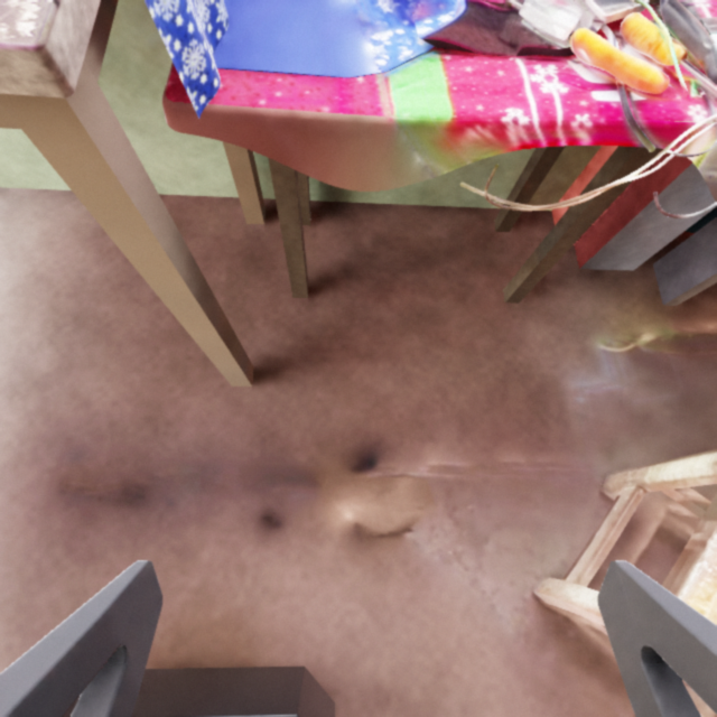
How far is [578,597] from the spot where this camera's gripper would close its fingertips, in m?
0.889

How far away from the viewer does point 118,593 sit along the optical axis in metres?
0.081

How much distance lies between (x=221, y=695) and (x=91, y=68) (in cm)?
87.8

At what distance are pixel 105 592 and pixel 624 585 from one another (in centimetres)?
10.2

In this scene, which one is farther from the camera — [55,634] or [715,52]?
[715,52]

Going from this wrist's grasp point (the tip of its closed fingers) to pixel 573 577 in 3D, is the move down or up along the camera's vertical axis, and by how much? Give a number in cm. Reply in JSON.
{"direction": "down", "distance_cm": 39.5}

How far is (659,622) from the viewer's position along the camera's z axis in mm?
78

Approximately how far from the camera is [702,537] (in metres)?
0.654

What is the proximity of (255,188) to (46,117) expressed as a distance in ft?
2.621

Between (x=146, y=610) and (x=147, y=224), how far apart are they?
452mm

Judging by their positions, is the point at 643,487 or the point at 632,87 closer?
the point at 632,87

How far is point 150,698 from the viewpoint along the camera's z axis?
0.708m

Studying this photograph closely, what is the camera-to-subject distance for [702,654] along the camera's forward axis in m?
0.069

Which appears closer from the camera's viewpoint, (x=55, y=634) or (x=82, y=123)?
(x=55, y=634)

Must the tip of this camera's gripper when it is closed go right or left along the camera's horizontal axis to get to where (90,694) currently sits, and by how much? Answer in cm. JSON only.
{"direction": "left", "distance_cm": 5.4}

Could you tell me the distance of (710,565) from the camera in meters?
0.591

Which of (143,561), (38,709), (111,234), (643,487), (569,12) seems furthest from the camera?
(643,487)

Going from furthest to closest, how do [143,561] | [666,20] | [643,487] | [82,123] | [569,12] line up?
[643,487]
[666,20]
[569,12]
[82,123]
[143,561]

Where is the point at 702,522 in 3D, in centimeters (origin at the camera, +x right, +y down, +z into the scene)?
(53.6, 25.5, 67.4)

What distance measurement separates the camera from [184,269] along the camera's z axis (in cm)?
57.3

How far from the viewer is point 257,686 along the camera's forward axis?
758 millimetres

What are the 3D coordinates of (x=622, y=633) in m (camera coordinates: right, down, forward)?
(0.054, 0.057, 0.089)

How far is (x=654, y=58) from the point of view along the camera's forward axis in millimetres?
516

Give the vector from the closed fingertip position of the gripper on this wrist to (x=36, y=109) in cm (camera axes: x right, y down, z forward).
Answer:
(-24.6, -23.5, 22.8)

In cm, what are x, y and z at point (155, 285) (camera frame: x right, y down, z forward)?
(-27.3, -9.9, 58.2)

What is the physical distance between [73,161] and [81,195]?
47 mm

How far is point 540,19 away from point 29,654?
2.228 ft
